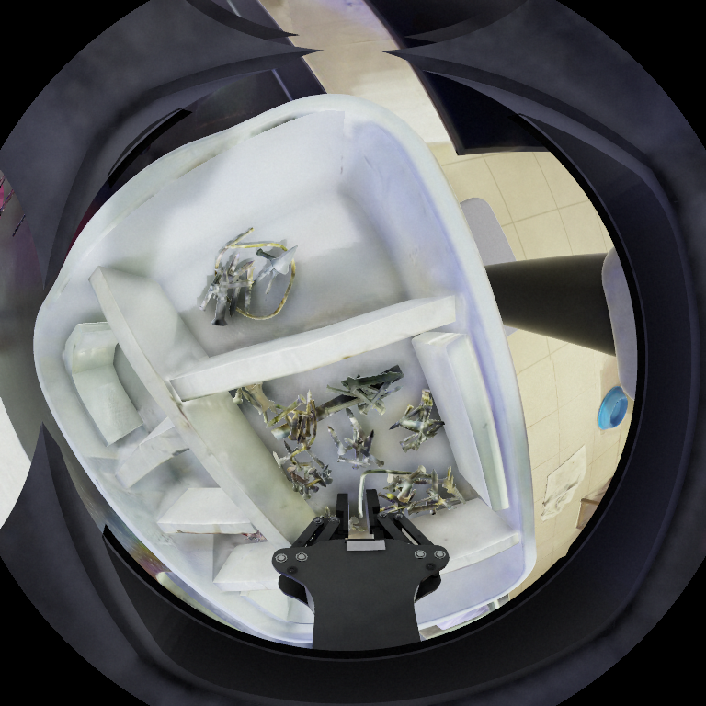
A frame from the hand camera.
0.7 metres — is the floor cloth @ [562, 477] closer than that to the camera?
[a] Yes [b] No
b
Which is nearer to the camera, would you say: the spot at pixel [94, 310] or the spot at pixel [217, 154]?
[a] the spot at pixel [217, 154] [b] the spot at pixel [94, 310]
a
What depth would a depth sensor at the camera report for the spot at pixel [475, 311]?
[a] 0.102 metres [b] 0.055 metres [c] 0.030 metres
a
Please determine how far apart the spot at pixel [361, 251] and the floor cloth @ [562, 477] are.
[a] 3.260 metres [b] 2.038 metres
b
